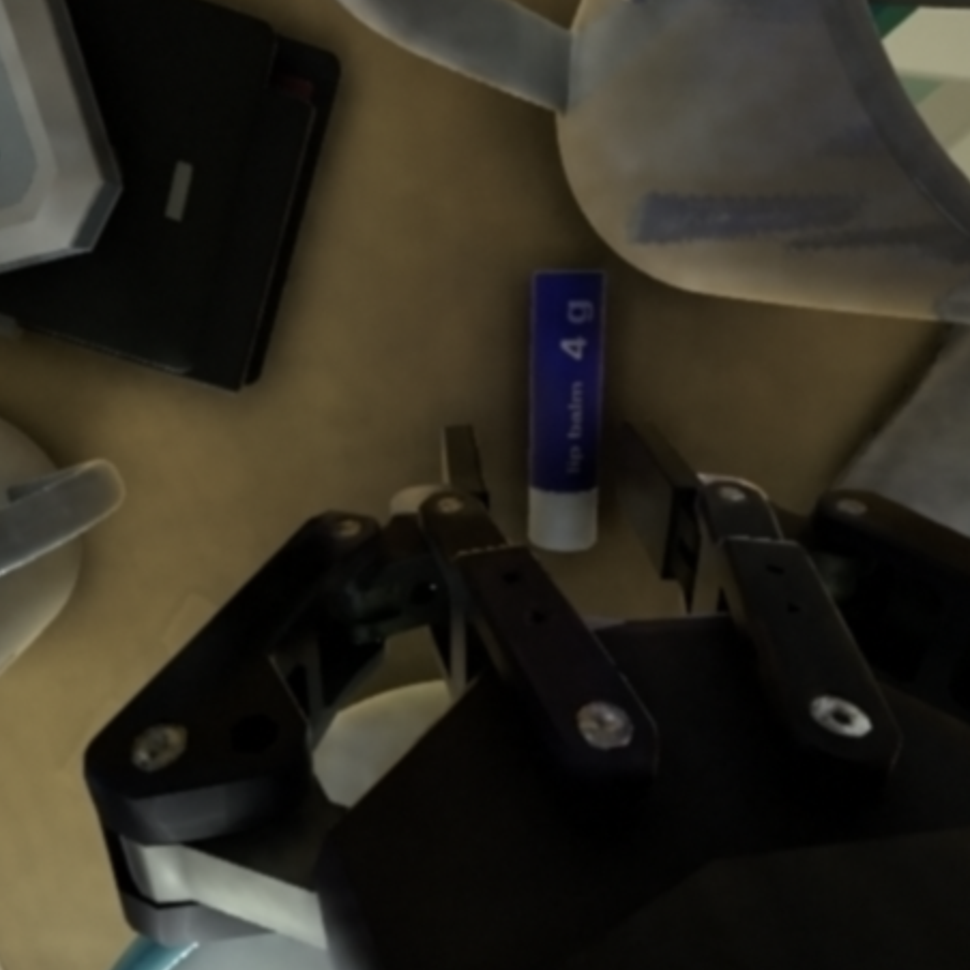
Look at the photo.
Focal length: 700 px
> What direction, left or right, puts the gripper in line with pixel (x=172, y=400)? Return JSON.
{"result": "left"}
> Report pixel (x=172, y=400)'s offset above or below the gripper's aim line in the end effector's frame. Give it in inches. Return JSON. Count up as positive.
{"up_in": 0.3}
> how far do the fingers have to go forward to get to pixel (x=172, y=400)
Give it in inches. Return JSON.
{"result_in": 0.7}
